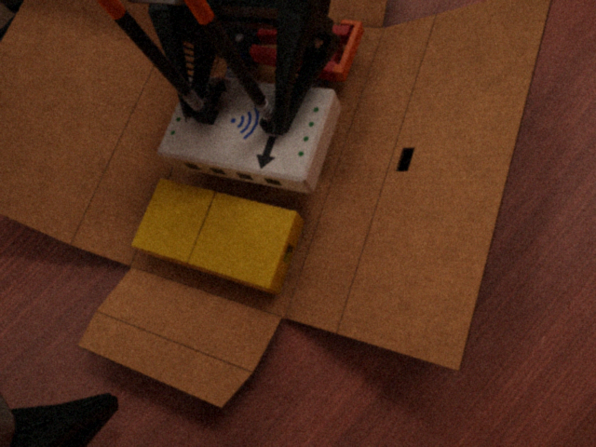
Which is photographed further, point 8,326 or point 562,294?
point 8,326

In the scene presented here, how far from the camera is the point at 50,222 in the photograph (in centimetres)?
40.8

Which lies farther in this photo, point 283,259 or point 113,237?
point 113,237

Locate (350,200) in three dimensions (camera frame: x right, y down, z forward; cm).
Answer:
(4.0, -1.7, 36.0)

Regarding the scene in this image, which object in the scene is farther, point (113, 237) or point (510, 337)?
point (113, 237)

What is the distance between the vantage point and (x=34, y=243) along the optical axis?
452 millimetres

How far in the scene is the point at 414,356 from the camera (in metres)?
0.28

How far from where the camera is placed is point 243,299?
1.214 feet

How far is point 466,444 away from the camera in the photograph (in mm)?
299

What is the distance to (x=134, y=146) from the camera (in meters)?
0.43

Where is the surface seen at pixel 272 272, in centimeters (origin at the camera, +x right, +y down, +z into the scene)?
(-1.8, 3.5, 34.4)

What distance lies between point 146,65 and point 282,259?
238mm

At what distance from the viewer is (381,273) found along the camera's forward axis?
31.6cm

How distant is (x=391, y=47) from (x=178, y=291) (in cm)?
26.8

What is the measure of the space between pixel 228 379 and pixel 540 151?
27.5 centimetres

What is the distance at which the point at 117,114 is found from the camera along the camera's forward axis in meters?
0.43

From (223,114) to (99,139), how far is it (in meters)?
0.13
